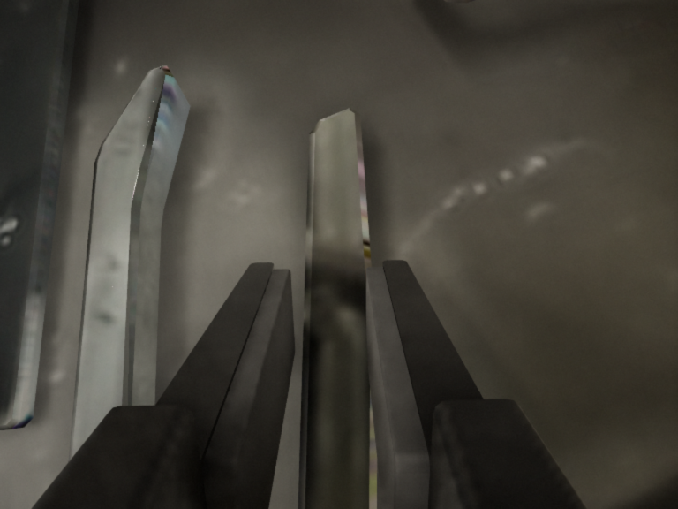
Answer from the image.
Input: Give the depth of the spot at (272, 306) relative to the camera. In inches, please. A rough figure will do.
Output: 3 in
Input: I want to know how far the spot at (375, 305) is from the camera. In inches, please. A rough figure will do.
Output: 3 in
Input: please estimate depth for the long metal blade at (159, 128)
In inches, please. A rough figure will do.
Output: 4 in
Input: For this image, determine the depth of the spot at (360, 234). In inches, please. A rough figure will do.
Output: 4 in
